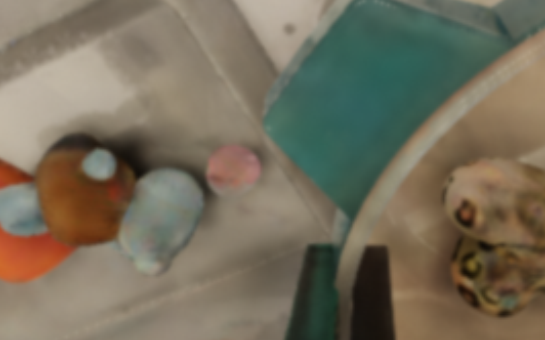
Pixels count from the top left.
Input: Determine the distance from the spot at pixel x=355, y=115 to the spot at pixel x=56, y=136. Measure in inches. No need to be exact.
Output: 9 inches
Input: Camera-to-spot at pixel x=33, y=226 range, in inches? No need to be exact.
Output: 11 inches
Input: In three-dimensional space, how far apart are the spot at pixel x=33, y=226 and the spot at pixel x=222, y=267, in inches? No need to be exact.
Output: 3 inches
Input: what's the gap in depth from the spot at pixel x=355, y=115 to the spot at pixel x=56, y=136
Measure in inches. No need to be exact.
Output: 8 inches
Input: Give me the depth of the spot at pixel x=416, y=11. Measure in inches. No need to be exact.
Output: 3 inches
